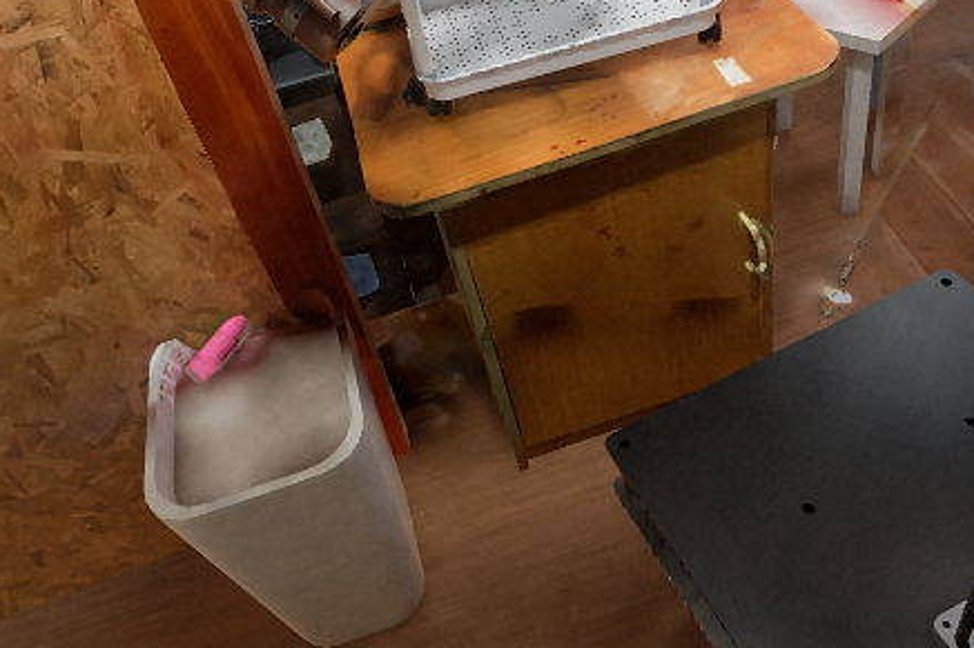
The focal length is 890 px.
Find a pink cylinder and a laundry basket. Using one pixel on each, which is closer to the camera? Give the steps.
Pink cylinder: at (206, 370), depth ≈ 115.2 cm
Laundry basket: at (270, 488), depth ≈ 97.3 cm
Comparison: 97.3 < 115.2
Closer to the camera: laundry basket
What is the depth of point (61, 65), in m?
0.921
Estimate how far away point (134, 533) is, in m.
1.388
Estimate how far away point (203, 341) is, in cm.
120.7
